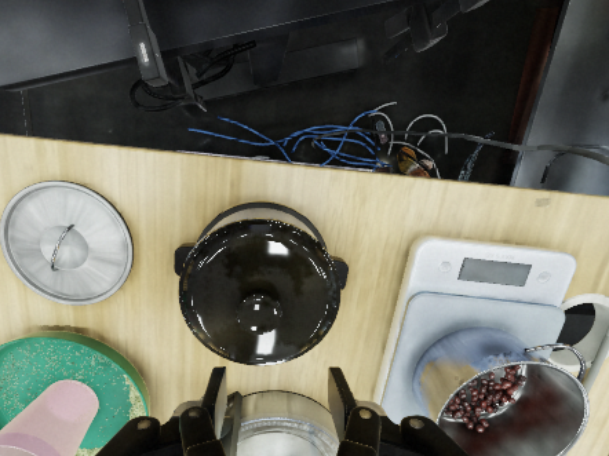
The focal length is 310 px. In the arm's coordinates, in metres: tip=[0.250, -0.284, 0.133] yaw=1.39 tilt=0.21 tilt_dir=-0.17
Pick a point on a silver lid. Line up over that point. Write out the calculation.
Silver lid: at (57, 237)
Spot straight below the gripper: (274, 323)
Offset right in the picture ≈ -0.200 m
Offset up in the picture ≈ 0.044 m
Picture right, in the arm's axes = (cos(yaw), sin(yaw)) = (cos(1.39), sin(1.39)) = (0.180, 0.984)
Picture up, in the arm's axes = (-sin(yaw), cos(yaw)) = (-0.984, 0.180)
Move = offset right * picture right + offset up * picture up = -0.200 * (0.180, 0.984) + 0.044 * (-0.984, 0.180) = (-0.079, -0.189) m
Target = tip + move = (0.250, -0.284) + (-0.079, -0.189) = (0.171, -0.473) m
Distance to move = sqrt((-0.079)^2 + (-0.189)^2) = 0.205 m
Already lined up (within 0.02 m)? 0.205 >= 0.02, so no
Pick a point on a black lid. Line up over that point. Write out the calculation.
Black lid: at (250, 273)
Spot straight below the gripper: (274, 323)
Offset right in the picture ≈ -0.018 m
Offset up in the picture ≈ 0.041 m
Picture right, in the arm's axes = (cos(yaw), sin(yaw)) = (cos(1.39), sin(1.39)) = (0.180, 0.984)
Picture up, in the arm's axes = (-sin(yaw), cos(yaw)) = (-0.984, 0.180)
Move = offset right * picture right + offset up * picture up = -0.018 * (0.180, 0.984) + 0.041 * (-0.984, 0.180) = (-0.044, -0.010) m
Target = tip + move = (0.250, -0.284) + (-0.044, -0.010) = (0.206, -0.294) m
Distance to move = sqrt((-0.044)^2 + (-0.010)^2) = 0.045 m
Already lined up (within 0.02 m)? 0.045 >= 0.02, so no
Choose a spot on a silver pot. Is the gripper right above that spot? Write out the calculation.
Silver pot: at (547, 436)
Spot straight below the gripper: (274, 323)
Offset right in the picture ≈ 0.237 m
Offset up in the picture ≈ -0.117 m
Picture right, in the arm's axes = (cos(yaw), sin(yaw)) = (cos(1.39), sin(1.39)) = (0.180, 0.984)
Picture up, in the arm's axes = (-sin(yaw), cos(yaw)) = (-0.984, 0.180)
Move = offset right * picture right + offset up * picture up = 0.237 * (0.180, 0.984) + (-0.117) * (-0.984, 0.180) = (0.158, 0.212) m
Target = tip + move = (0.250, -0.284) + (0.158, 0.212) = (0.408, -0.072) m
Distance to move = sqrt(0.158^2 + 0.212^2) = 0.264 m
Lined up (within 0.02 m)? 0.264 >= 0.02, so no
